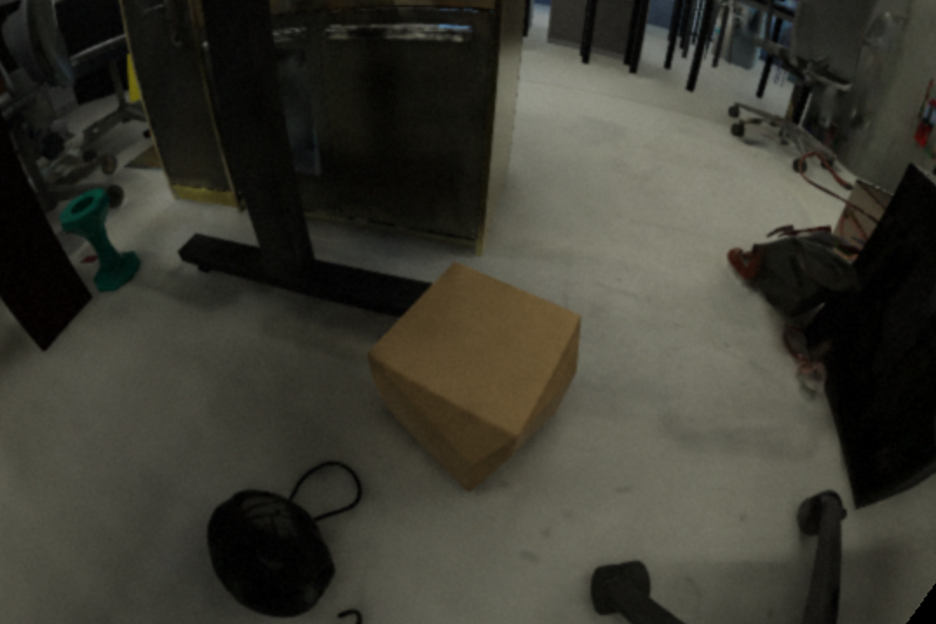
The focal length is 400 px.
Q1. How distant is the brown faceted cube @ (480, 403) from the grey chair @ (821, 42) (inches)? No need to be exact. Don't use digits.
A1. Eighty inches.

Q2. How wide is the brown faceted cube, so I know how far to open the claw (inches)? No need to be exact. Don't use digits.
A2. Nine inches.

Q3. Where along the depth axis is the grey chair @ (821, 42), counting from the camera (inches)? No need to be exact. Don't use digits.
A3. Forty inches.

